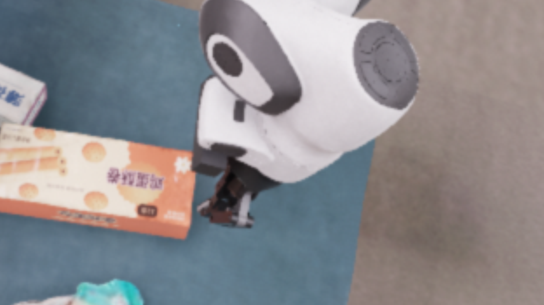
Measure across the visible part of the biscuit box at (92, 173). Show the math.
Actual size ≈ 9.9 cm
Edges: (85, 224), (98, 137)
Size in pixels = √((98 − 85)² + (224 − 137)²) = 88 px
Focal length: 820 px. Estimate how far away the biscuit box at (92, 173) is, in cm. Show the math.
Depth = focal length × actual size ÷ size in pixels = 820 × 9.9 ÷ 88 = 92.2 cm
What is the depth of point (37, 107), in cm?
97.1
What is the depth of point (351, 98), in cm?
61.9
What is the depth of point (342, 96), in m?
0.623
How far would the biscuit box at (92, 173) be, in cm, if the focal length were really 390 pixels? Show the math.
Depth = focal length × actual size ÷ size in pixels = 390 × 9.9 ÷ 88 = 43.9 cm
